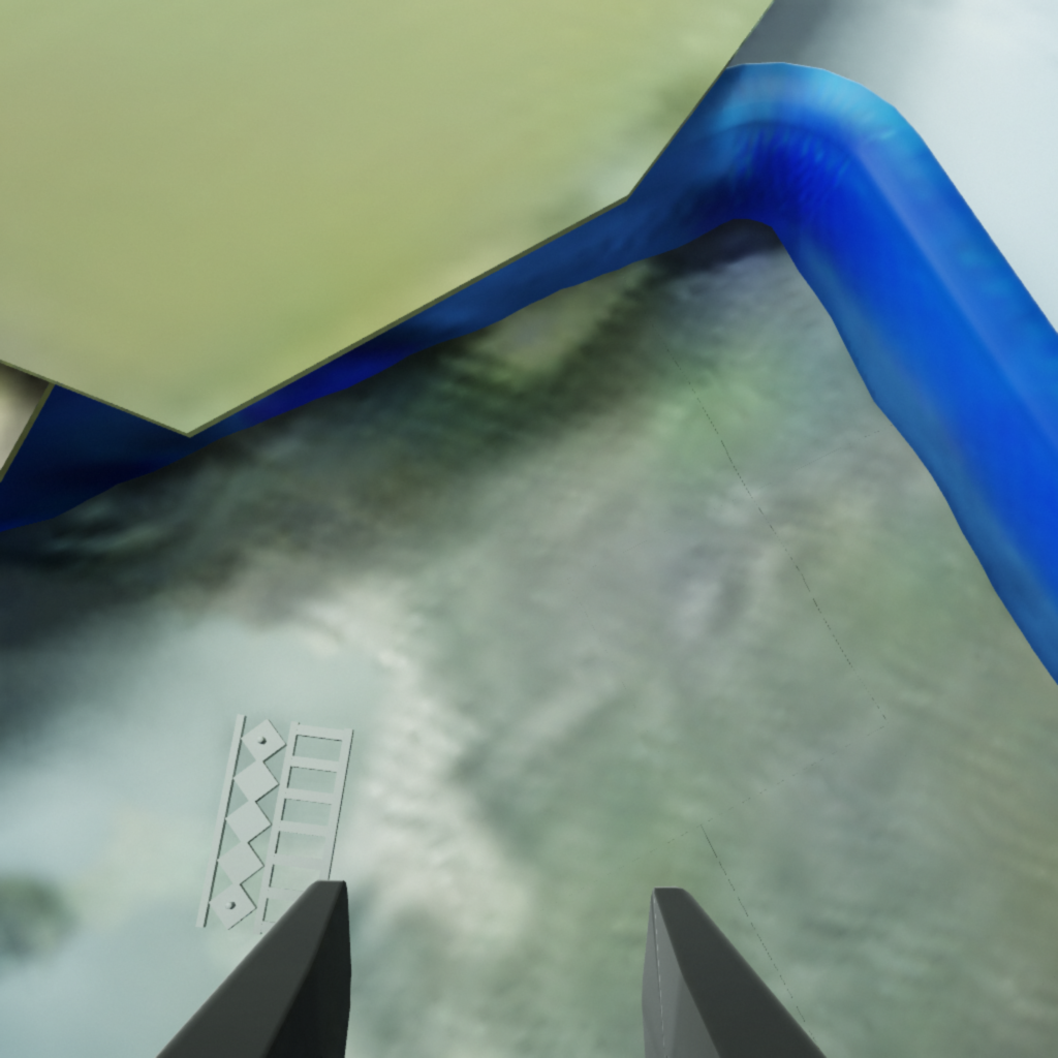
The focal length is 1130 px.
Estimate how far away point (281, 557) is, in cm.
16.5
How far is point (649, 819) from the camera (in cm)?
15.8
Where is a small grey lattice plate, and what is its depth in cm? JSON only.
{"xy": [266, 748], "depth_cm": 15.5}
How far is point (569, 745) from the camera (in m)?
0.160
